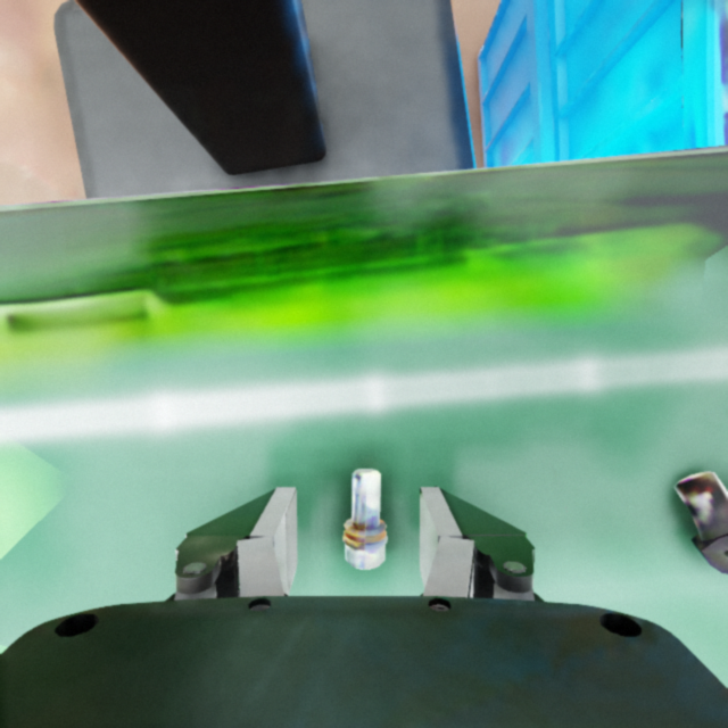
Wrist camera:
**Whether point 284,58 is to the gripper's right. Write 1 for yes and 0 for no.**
0

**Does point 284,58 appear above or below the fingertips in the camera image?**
In the camera image, point 284,58 is above the fingertips.

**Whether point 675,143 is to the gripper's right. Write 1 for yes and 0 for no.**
1

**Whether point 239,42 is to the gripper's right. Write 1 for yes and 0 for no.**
0

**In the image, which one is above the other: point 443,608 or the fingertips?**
In the image, the fingertips are above point 443,608.

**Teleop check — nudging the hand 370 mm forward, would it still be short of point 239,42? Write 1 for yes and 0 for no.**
0

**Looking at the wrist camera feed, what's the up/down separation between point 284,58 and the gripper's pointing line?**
It's 303 mm up.

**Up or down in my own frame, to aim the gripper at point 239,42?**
It's up.

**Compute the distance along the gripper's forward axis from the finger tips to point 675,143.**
245 mm from the fingertips.

